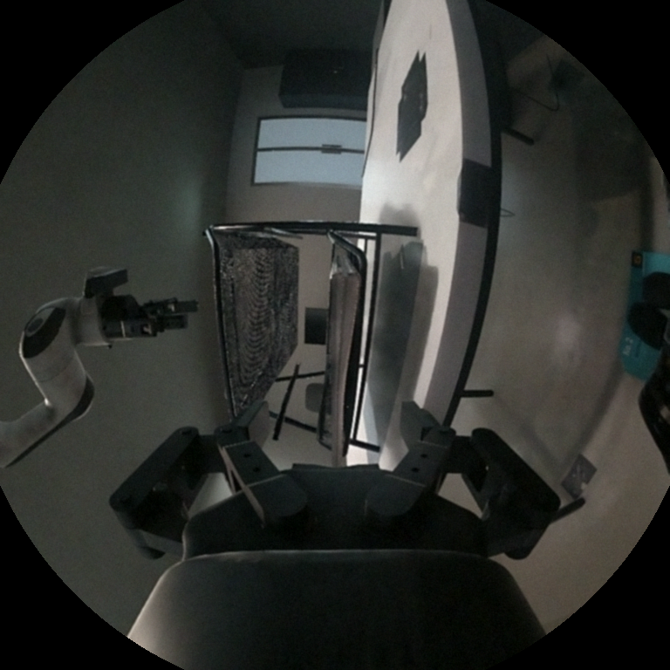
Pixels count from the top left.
Q: How big is the depth gap between the point at 400,206 and the black mesh file tray at 223,239, in centimetres? Digits only.
A: 6.7
Q: How big is the depth gap between the point at 279,362 and the point at 439,282, in centimetres? Digits only.
A: 25.7
Q: How big is the depth gap between the point at 536,212 and the point at 335,273, in centimetres? Digits only.
A: 55.9
Q: How big is the depth gap between the point at 567,302 and the point at 222,324, in centimetres? Digits only.
A: 40.5
Q: Estimate the real-world distance between the black mesh file tray at 223,239 and the point at 335,273. Report lengths in centimetres. Digits only.
A: 13.8
